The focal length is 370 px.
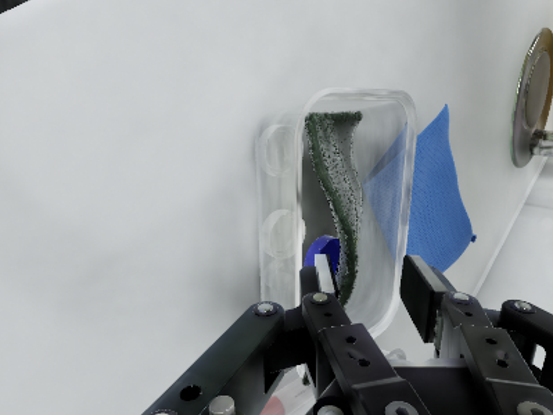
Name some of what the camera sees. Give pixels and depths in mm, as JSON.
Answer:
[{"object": "dark green cloth", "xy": [333, 133], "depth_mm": 222}]

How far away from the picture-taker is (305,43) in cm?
23.7

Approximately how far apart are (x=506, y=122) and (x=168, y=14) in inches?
20.73

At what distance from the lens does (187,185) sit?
200 millimetres

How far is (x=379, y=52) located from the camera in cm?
28.9

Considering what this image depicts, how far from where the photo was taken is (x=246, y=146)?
221mm

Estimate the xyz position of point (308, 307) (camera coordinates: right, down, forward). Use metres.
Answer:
(0.011, 0.032, 0.116)

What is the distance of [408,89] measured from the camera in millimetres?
327

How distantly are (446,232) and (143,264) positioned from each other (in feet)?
1.042

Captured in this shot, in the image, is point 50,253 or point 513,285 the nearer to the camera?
point 50,253

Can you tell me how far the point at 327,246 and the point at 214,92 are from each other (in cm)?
14.4

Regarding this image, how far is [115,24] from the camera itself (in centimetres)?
16.5

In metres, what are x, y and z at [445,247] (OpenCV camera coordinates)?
(0.191, 0.046, 0.392)

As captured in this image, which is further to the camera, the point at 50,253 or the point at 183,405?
the point at 50,253

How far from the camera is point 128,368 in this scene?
197 mm

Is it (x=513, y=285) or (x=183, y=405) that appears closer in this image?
(x=183, y=405)

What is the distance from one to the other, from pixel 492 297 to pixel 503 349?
0.579 m

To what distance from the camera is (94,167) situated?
170mm
